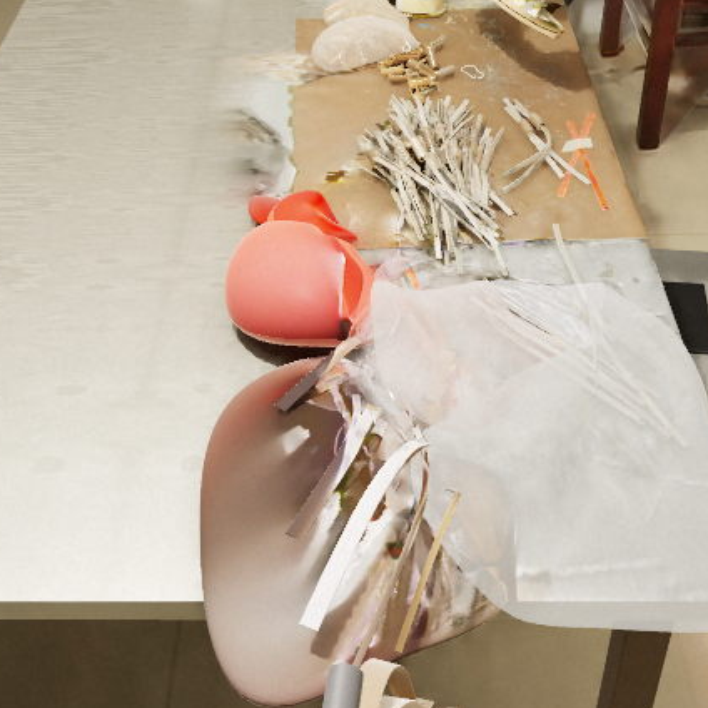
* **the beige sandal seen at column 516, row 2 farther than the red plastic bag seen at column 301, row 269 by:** 40 cm
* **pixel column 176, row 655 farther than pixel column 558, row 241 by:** 40 cm
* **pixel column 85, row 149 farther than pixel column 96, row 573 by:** 57 cm
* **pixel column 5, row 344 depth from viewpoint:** 130 cm
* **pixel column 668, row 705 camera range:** 173 cm
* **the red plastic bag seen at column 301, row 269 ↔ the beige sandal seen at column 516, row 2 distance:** 66 cm
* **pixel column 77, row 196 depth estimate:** 153 cm
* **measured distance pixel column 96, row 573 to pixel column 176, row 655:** 80 cm
